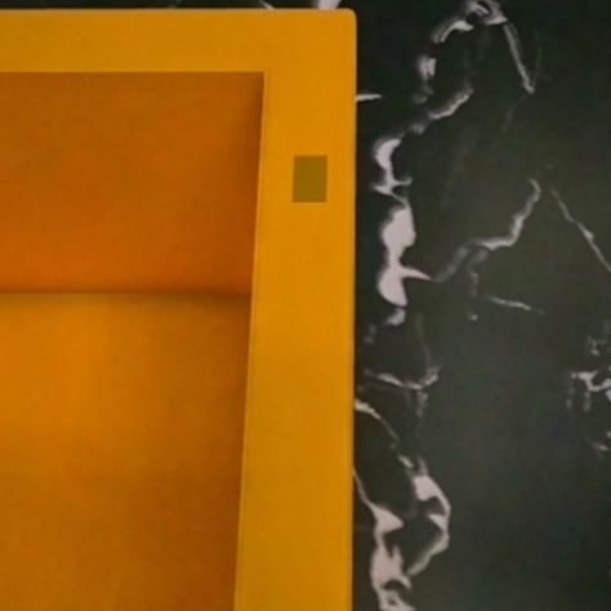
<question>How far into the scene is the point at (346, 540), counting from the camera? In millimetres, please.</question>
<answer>Around 93 mm</answer>
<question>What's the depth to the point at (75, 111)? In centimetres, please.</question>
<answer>Around 13.8 cm</answer>
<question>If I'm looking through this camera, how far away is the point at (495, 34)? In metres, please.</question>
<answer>Around 0.238 m</answer>
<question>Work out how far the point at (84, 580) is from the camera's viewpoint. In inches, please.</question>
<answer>Around 6.5 in</answer>
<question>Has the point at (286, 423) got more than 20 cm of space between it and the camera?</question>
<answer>No</answer>
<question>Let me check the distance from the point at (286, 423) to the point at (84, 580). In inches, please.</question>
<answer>Around 3.6 in</answer>
